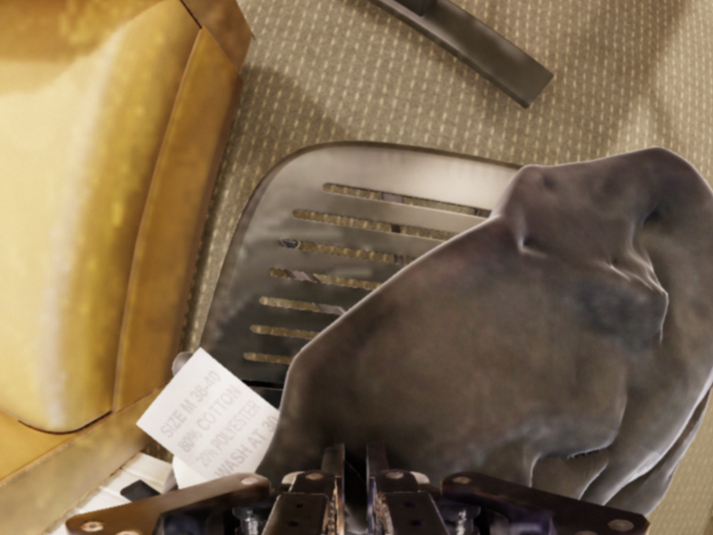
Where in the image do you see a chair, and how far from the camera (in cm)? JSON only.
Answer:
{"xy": [409, 171], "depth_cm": 37.8}

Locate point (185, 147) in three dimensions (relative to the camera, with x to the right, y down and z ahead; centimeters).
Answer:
(-25.0, -17.4, 60.7)

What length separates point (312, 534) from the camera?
0.249 ft

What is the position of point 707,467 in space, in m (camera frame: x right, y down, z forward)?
(0.899, 0.516, 0.822)

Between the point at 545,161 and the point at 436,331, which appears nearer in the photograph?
the point at 436,331

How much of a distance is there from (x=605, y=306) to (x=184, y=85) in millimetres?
566

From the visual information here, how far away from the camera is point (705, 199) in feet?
0.697

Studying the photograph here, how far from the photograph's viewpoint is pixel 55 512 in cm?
41.3

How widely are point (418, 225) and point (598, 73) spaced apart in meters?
0.755

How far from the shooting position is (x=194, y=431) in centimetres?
16.0

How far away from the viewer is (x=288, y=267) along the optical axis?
372mm

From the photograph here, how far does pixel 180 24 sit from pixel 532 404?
564mm

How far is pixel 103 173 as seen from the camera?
439 mm

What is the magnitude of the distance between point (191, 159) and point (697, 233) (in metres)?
0.640

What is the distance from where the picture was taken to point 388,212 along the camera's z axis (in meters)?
0.375

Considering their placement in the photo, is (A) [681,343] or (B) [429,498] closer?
(B) [429,498]

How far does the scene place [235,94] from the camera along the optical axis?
0.734 metres

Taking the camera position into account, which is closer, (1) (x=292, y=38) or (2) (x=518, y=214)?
(2) (x=518, y=214)
